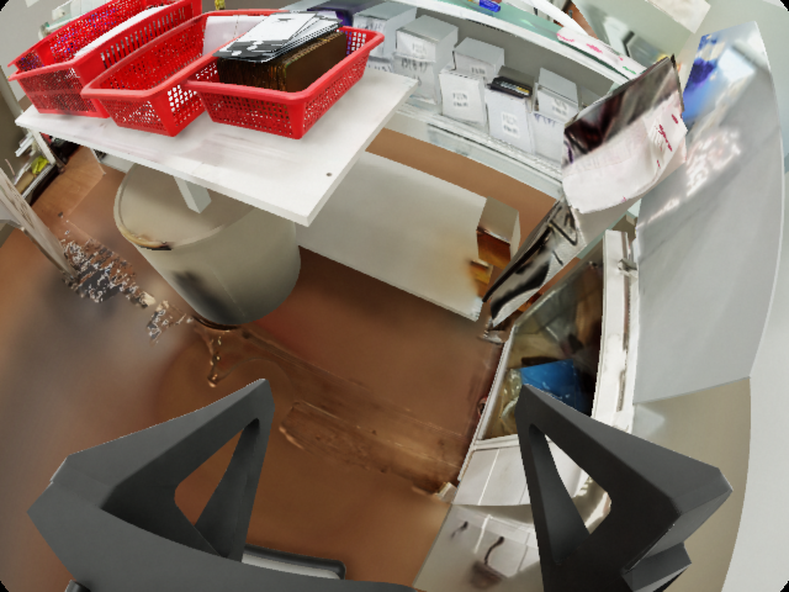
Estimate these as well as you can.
To get the tool pointing straight at the spot at pixel (264, 51), which way do I go and by how much? Answer: Left: 14.6 cm, up: 20.9 cm
The red basket located at (159, 102): still ahead of the fingertips after they advance 10 cm in the direction they face? Answer: Yes
How far past the fingertips, in the pointing direction, is the spot at pixel (258, 68)? Answer: ~28.2 cm
What direction, left or right, puts the gripper in line with the red basket located at (159, 102)? Answer: Left
How far does the camera sit from the spot at pixel (264, 51)? Answer: ~27.9 cm
Tell me how the hand must move, in its own frame, to be at the spot at pixel (162, 109). Answer: Left: 27.8 cm, up: 16.3 cm, forward: 25.9 cm
Sideways move to line up with the spot at pixel (258, 68), please. Answer: Left: 15.6 cm
